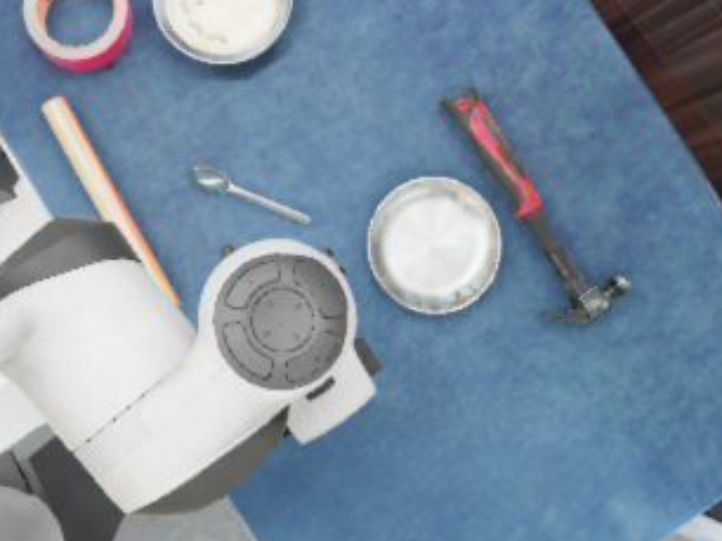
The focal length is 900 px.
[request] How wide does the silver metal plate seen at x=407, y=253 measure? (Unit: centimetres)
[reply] ~13.5 cm
